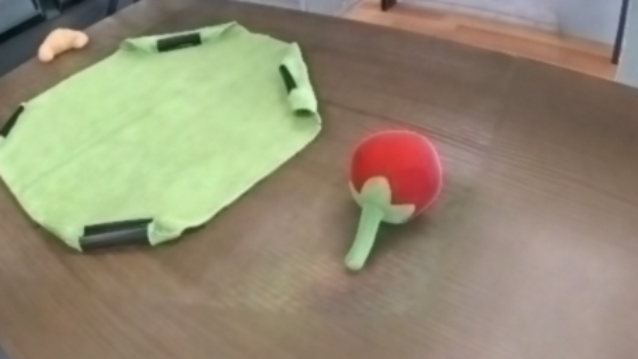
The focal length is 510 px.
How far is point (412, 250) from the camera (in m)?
0.27
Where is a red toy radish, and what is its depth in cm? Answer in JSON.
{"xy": [391, 192], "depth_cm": 25.6}
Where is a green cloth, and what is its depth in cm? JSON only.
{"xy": [142, 136], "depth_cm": 40.5}
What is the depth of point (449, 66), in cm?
41.1
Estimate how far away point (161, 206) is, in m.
0.33
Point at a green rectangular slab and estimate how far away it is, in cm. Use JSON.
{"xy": [17, 7], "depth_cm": 106.5}
